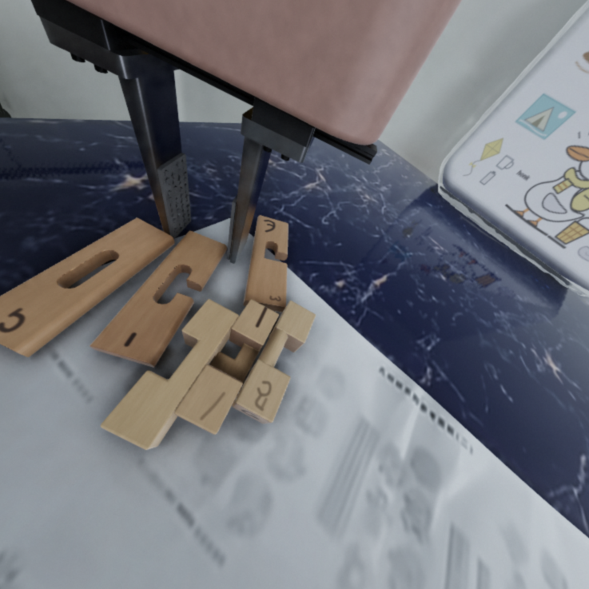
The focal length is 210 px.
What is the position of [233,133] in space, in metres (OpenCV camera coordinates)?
(-0.081, -0.215, 0.271)

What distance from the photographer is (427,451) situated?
0.13m

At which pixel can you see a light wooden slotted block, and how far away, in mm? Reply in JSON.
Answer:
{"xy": [15, 326], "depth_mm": 89}

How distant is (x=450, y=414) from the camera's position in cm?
15.1

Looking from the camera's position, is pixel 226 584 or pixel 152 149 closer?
pixel 226 584

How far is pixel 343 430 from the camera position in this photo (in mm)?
120

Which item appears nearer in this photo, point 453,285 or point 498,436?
point 498,436

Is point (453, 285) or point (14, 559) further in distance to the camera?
point (453, 285)

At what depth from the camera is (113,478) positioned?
0.08 metres

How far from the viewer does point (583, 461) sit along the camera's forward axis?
0.567ft

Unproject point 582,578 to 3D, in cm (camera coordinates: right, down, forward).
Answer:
(16.7, 16.4, 12.2)

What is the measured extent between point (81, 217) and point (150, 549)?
183mm

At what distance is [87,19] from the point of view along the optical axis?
2.52 inches

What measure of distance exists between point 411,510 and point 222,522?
0.10m

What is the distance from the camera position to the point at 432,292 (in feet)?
0.75

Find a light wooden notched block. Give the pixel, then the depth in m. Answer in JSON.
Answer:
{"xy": [273, 235], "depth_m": 0.175}

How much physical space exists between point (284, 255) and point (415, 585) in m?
0.19

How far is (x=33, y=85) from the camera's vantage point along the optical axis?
0.48 metres

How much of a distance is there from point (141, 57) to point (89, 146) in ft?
0.52
